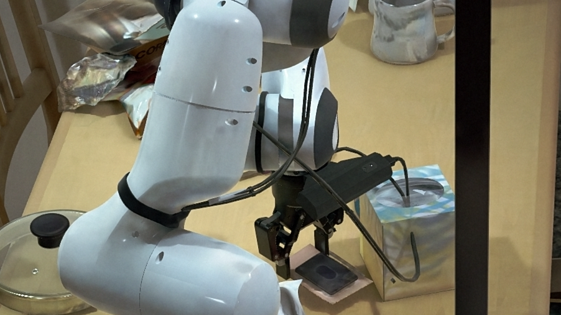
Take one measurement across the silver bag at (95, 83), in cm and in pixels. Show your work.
Real size: about 6.9 cm
Edges: (76, 62), (106, 95)
Apparent size = sqrt((106 - 76)^2 + (95 - 62)^2) = 45 px
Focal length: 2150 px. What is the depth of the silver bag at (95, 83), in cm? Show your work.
Depth = focal length * real size / apparent size = 2150 * 6.9 / 45 = 329.7 cm
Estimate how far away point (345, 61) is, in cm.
339.6
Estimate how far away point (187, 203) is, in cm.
226.4
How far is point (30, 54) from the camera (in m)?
3.821
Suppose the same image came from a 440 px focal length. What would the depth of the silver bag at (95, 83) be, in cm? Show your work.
Depth = focal length * real size / apparent size = 440 * 6.9 / 45 = 67.5 cm
